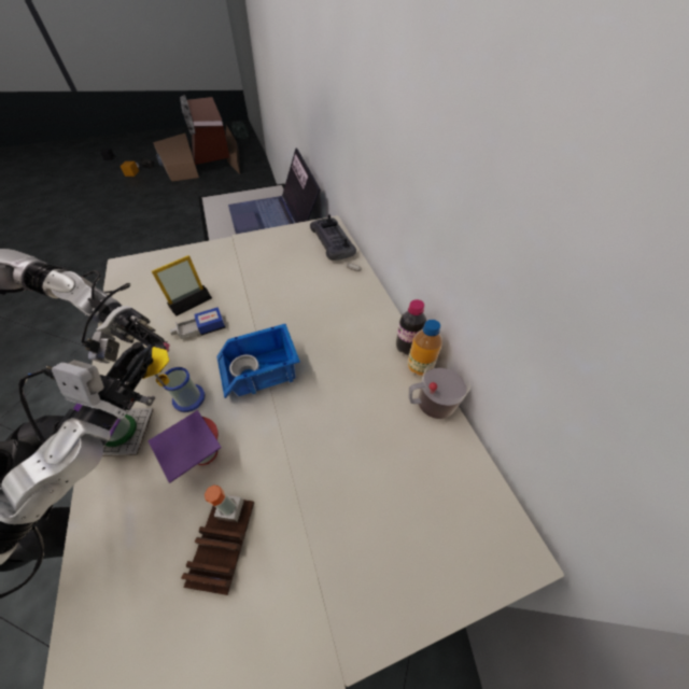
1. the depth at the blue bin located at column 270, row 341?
81.4 cm
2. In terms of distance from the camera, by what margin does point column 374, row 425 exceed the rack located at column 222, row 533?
15.7 cm
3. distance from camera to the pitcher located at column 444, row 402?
66.0 cm
